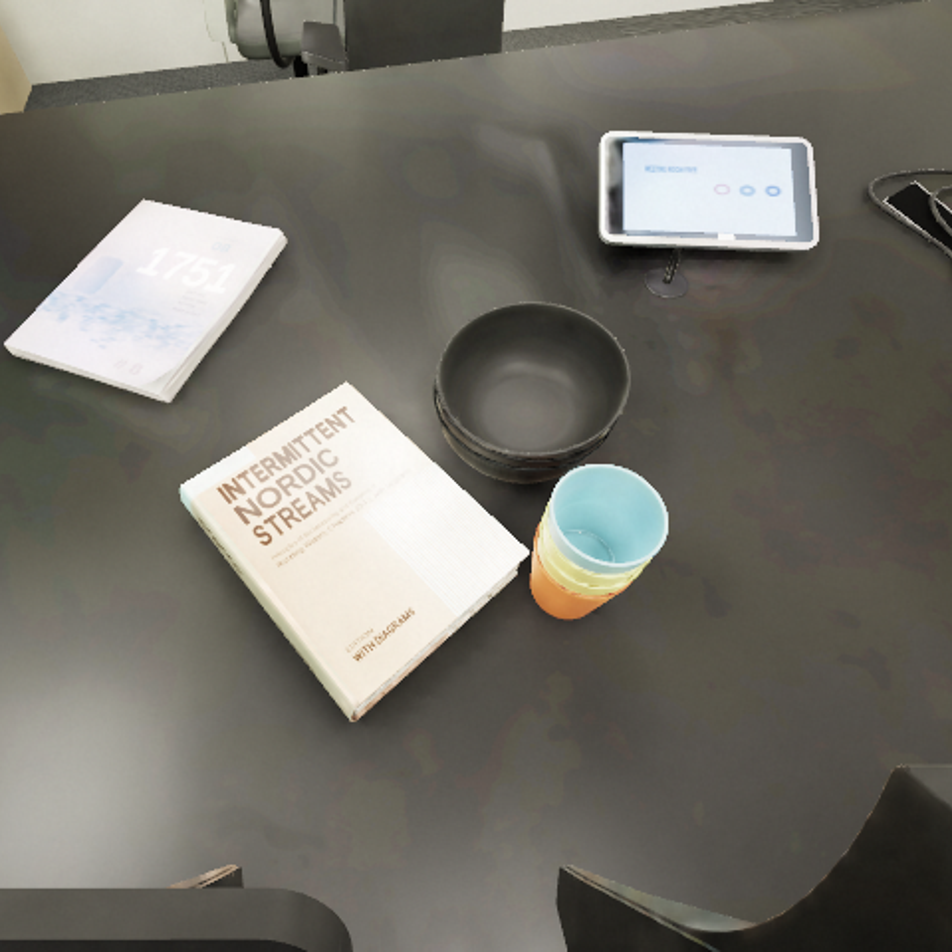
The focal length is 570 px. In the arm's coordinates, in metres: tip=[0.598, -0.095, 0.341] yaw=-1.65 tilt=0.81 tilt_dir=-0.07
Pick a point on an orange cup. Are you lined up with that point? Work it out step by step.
Orange cup: at (544, 582)
Going straight down, the gripper lands at: (412, 848)
Offset right in the image ≈ 0.101 m
Offset up in the image ≈ 0.171 m
Image right, in the arm's axes = (cos(yaw), sin(yaw)) = (cos(-1.65), sin(-1.65)) = (-0.079, -0.997)
Image up, in the arm's axes = (-sin(yaw), cos(yaw)) = (0.997, -0.079)
Move = offset right × image right + offset up × image up = 0.101 × (-0.079, -0.997) + 0.171 × (0.997, -0.079) = (0.163, -0.114) m
Goal = tip + move = (0.598, -0.095) + (0.163, -0.114) = (0.761, -0.209) m
Distance to move = √(0.163² + (-0.114)²) = 0.199 m
Lined up (within 0.02 m)? 0.199 ≥ 0.02, so no
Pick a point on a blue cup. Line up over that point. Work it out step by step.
Blue cup: at (595, 504)
Going straight down, the gripper lands at: (412, 848)
Offset right in the image ≈ 0.140 m
Offset up in the image ≈ 0.222 m
Image right, in the arm's axes = (cos(yaw), sin(yaw)) = (cos(-1.65), sin(-1.65)) = (-0.079, -0.997)
Image up, in the arm's axes = (-sin(yaw), cos(yaw)) = (0.997, -0.079)
Move = offset right × image right + offset up × image up = 0.140 × (-0.079, -0.997) + 0.222 × (0.997, -0.079) = (0.210, -0.157) m
Goal = tip + move = (0.598, -0.095) + (0.210, -0.157) = (0.808, -0.252) m
Distance to move = √(0.210² + (-0.157)²) = 0.262 m
Lined up before moving (within 0.02 m)? 0.262 ≥ 0.02, so no
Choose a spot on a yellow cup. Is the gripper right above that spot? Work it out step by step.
Yellow cup: at (550, 564)
Going straight down, the gripper lands at: (412, 848)
Offset right in the image ≈ 0.099 m
Offset up in the image ≈ 0.171 m
Image right, in the arm's axes = (cos(yaw), sin(yaw)) = (cos(-1.65), sin(-1.65)) = (-0.079, -0.997)
Image up, in the arm's axes = (-sin(yaw), cos(yaw)) = (0.997, -0.079)
Move = offset right × image right + offset up × image up = 0.099 × (-0.079, -0.997) + 0.171 × (0.997, -0.079) = (0.163, -0.112) m
Goal = tip + move = (0.598, -0.095) + (0.163, -0.112) = (0.761, -0.207) m
Distance to move = √(0.163² + (-0.112)²) = 0.198 m
Lined up (within 0.02 m)? 0.198 ≥ 0.02, so no
